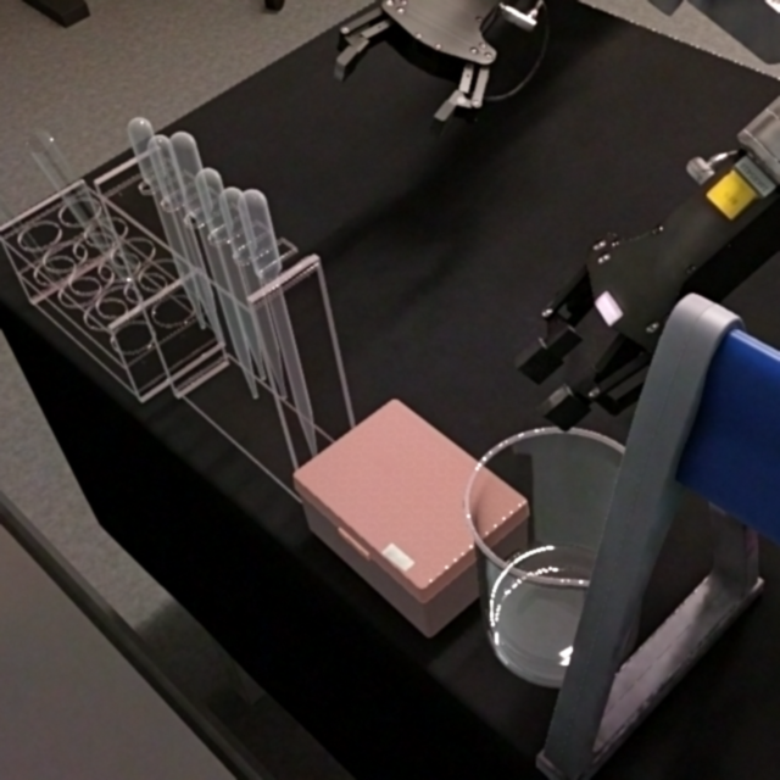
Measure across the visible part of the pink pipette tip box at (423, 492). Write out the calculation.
Real size ≈ 9.6 cm
Opposite edges: (354, 569), (463, 450)
Apparent size = sqrt((463 - 354)^2 + (569 - 450)^2) = 161 px
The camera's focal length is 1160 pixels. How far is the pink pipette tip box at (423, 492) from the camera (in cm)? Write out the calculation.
Distance = focal length * real size / apparent size = 1160 * 9.6 / 161 = 69.2 cm
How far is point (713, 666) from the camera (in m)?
0.630
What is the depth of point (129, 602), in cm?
158.6
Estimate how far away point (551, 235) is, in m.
0.880
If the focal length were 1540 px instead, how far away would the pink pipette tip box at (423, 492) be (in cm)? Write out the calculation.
Distance = focal length * real size / apparent size = 1540 * 9.6 / 161 = 91.8 cm
